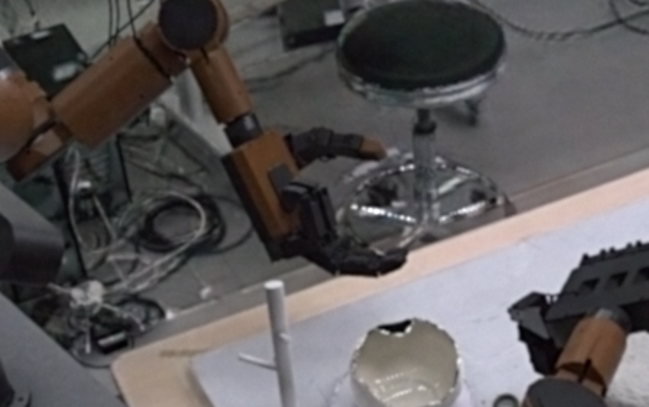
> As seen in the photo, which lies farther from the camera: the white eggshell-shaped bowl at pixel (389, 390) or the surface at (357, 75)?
The surface at (357, 75).
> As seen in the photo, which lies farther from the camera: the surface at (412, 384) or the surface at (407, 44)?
The surface at (407, 44).
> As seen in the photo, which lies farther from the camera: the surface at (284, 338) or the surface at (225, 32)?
The surface at (225, 32).
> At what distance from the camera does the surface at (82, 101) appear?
Around 1.68m.
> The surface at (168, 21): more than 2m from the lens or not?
No.
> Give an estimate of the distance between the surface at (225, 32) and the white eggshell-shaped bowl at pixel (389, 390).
Around 0.49m.
